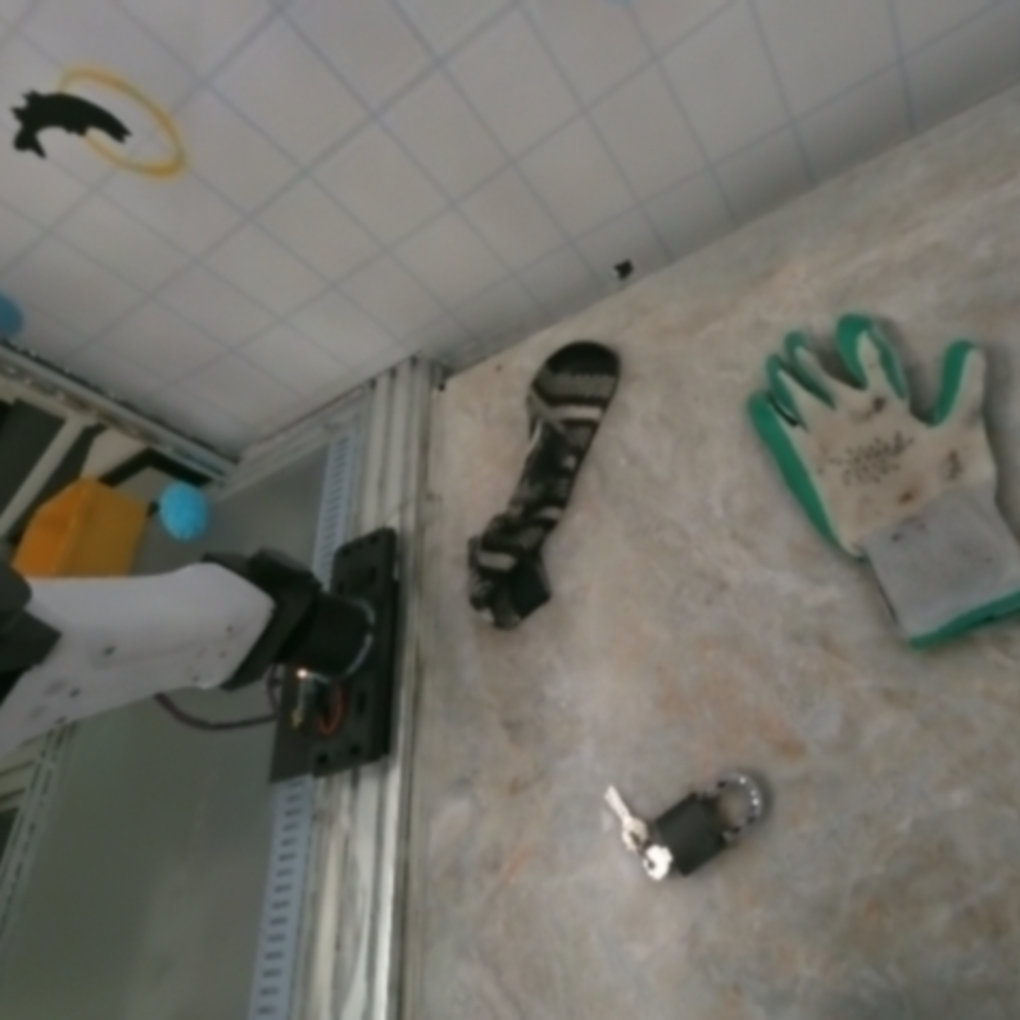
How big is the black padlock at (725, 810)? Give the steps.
Actual size: about 5.9 cm
Edges: (667, 849), (758, 789)
Apparent size = sqrt((758 - 667)^2 + (849 - 789)^2) = 109 px
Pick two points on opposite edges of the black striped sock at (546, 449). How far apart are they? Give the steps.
Actual size: about 24.4 cm
Edges: (491, 626), (581, 340)
Apparent size = sqrt((581 - 491)^2 + (626 - 340)^2) = 300 px
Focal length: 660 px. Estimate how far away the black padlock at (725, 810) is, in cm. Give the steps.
Depth = focal length * actual size / apparent size = 660 * 5.9 / 109 = 35.7 cm
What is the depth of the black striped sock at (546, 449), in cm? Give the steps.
Depth = focal length * actual size / apparent size = 660 * 24.4 / 300 = 53.7 cm
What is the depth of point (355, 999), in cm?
42.8
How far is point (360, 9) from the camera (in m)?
0.441
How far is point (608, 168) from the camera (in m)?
0.552
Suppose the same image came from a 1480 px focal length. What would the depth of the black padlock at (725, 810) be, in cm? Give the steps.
Depth = focal length * actual size / apparent size = 1480 * 5.9 / 109 = 80.1 cm
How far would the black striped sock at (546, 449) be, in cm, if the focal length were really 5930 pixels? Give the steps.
Depth = focal length * actual size / apparent size = 5930 * 24.4 / 300 = 482.3 cm
